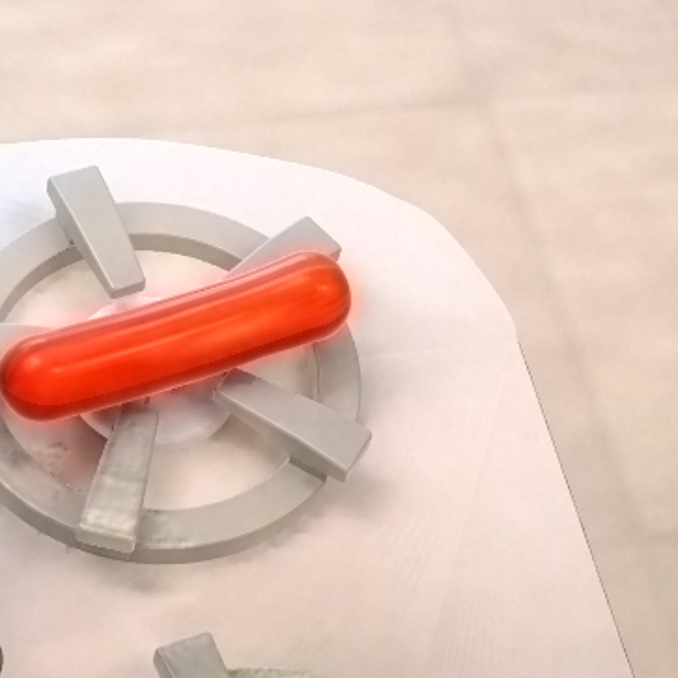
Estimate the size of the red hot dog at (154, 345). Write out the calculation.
Physical size ≈ 11.1 cm
Endpoints: (0, 394), (349, 284)
Size in pixels = √((349 − 0)² + (394 − 284)²) = 366 px
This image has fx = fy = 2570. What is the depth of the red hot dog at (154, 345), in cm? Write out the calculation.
Distance from the camera = focal length × physical size / size in pixels = 2570 × 11.1 / 366 = 77.9 cm
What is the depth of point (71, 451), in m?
0.783
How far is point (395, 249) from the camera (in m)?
0.843
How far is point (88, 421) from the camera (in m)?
0.786
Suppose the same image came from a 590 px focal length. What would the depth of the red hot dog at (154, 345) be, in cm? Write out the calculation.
Distance from the camera = focal length × physical size / size in pixels = 590 × 11.1 / 366 = 17.9 cm
